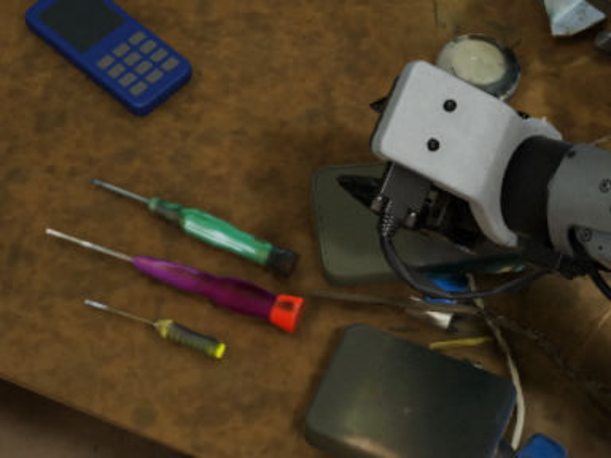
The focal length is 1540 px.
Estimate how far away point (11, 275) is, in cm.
90.2
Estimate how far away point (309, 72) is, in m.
0.99
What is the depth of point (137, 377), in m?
0.87
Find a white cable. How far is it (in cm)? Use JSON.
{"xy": [498, 336], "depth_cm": 88.9}
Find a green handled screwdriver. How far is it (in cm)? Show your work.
Position in the image: (237, 240)
Edge pixels: (90, 178), (296, 267)
Span in pixels = sqrt((296 - 90)**2 + (267 - 178)**2) = 224 px
Actual span ~ 14.1 cm
Distance from the camera = focal length * actual span / span in pixels = 1540 * 14.1 / 224 = 96.9 cm
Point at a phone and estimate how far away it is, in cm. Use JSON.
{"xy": [81, 23], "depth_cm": 98.8}
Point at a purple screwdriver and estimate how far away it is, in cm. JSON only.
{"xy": [276, 306], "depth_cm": 87.9}
